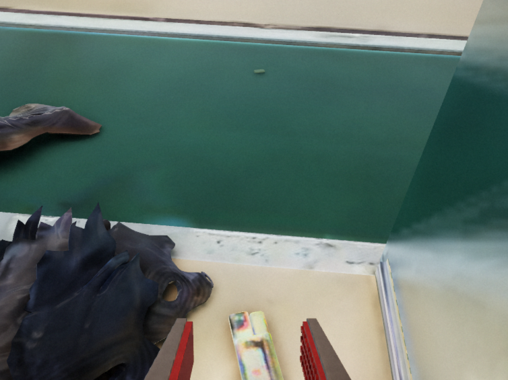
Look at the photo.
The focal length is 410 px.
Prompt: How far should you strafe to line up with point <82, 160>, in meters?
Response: left 0.168 meters

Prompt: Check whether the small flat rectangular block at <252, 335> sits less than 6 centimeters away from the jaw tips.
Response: no

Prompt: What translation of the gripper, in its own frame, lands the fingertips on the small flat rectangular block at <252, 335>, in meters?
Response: right 0.005 meters / down 0.037 meters / forward 0.073 meters

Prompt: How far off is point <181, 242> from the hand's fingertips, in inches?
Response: around 6.4 inches

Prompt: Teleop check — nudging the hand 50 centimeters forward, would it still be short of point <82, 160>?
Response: no

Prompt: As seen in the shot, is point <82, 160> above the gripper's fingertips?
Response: yes

